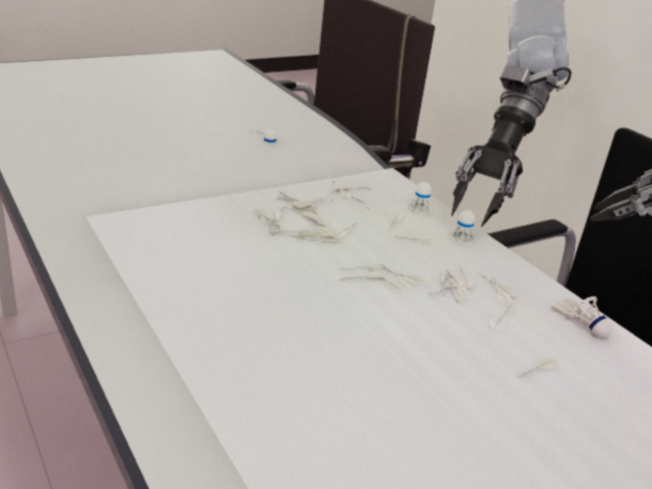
> The point at (173, 103): how much farther than the point at (517, 260)? Spell it out.
Forty-eight centimetres.
> What is the distance between the shuttlecock at (601, 330) and the point at (83, 463), measured point to point? Spell it out.
One hundred eighteen centimetres.
> Find the depth of the shuttlecock at (601, 330). Spell it out.
Ninety-nine centimetres.
> Tell me how far into the scene the point at (527, 304) sits, measured from the camera. Spell it out.
One hundred six centimetres.
> From the camera, how far is the point at (501, 108)? Spell it out.
One hundred twenty-two centimetres.
> Of the two, the point at (242, 294) and the point at (83, 463), which is closest to the camera?
The point at (242, 294).
> Give me the range from the camera to the point at (269, 210). Spell it out.
One hundred twenty-three centimetres.
